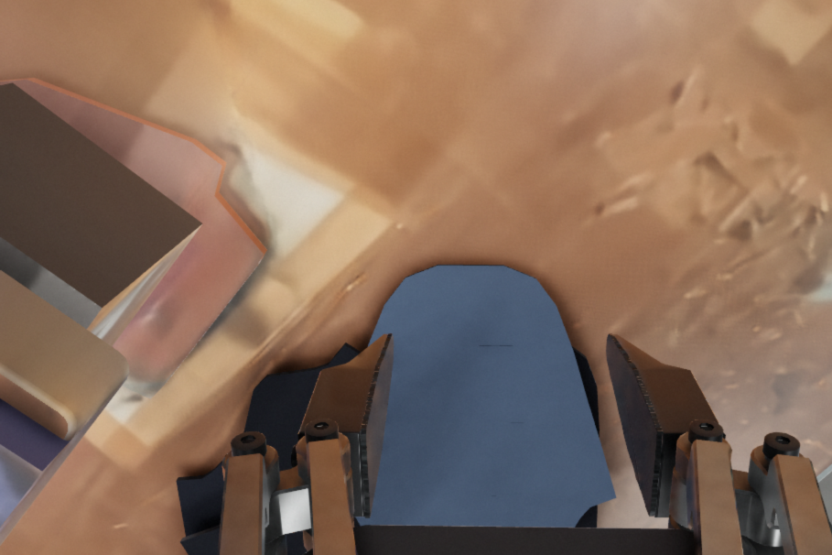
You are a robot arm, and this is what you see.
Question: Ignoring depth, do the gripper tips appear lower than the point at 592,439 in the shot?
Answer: No

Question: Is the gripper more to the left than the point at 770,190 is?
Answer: Yes

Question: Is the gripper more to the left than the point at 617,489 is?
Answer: Yes

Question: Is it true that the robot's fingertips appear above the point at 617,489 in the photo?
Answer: Yes

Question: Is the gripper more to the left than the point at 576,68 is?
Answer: Yes

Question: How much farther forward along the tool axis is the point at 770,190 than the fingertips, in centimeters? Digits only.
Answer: 8.1

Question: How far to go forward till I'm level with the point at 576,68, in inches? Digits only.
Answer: 3.3

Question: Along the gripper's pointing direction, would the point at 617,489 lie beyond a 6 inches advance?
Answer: No

